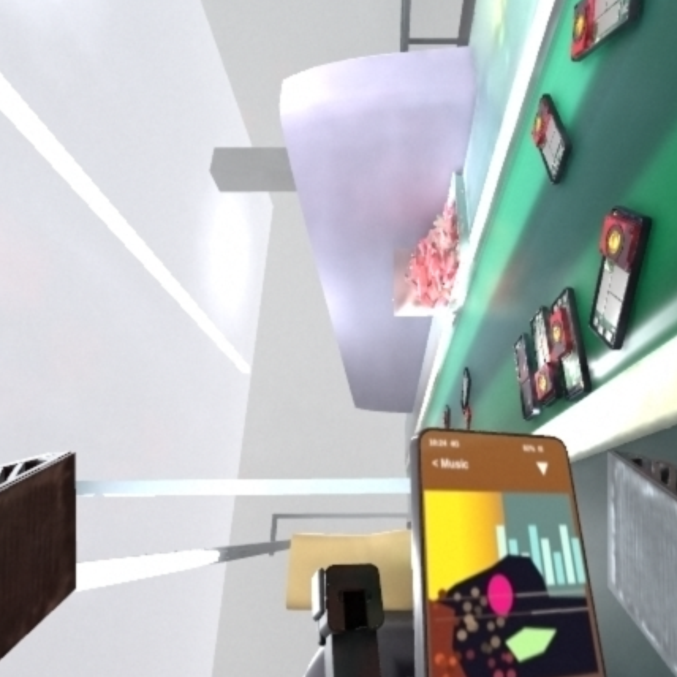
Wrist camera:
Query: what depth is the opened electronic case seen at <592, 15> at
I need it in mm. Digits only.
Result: 366
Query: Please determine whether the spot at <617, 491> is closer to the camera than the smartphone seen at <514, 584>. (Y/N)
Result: Y
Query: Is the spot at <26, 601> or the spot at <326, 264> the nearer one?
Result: spot at <26, 601>
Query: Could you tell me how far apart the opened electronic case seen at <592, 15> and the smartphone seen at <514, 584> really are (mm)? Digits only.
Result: 463
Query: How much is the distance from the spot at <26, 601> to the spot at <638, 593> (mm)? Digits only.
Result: 100
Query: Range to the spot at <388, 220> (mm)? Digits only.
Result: 1234
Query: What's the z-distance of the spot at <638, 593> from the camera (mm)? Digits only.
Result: 72
